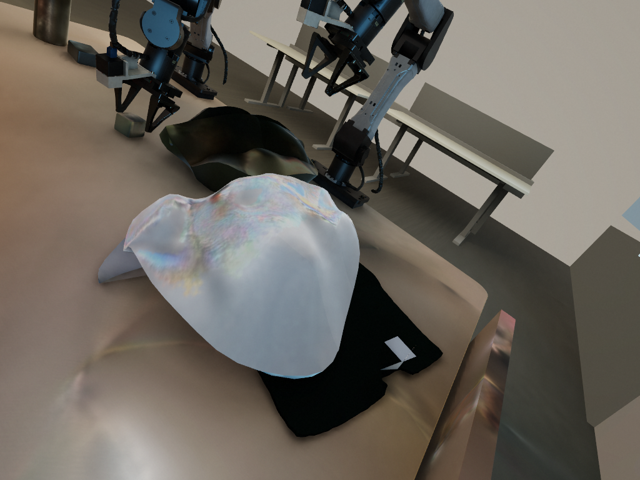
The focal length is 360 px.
Estimate the real-world distance between the dark blue-grey block @ (x=77, y=49) and the surface at (x=114, y=137). 413 mm.
Check if the dark blue-grey block @ (x=77, y=49) is closer to camera than the small grey-green block @ (x=127, y=120). Return a boolean. False
i need the depth for the surface at (x=365, y=457) 362 mm.
How far back from the lens is the surface at (x=97, y=133)? 658 mm.
Do you think the surface at (x=174, y=299) or the surface at (x=114, y=137) is closer to the camera? The surface at (x=174, y=299).
